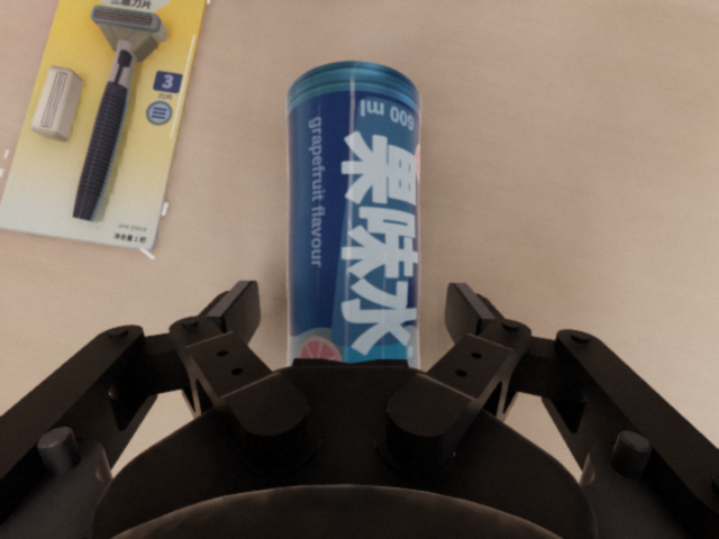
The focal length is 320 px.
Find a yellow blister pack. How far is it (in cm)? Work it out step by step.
Location: (61, 189)
Edge pixels: (30, 99), (179, 129)
Apparent span = sqrt((179 - 30)^2 + (129 - 99)^2) = 152 px
Physical span: about 9.3 cm
Depth = focal length * physical span / apparent span = 320 * 9.3 / 152 = 19.6 cm
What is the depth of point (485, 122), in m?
0.20
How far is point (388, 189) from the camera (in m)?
0.13
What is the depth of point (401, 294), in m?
0.13
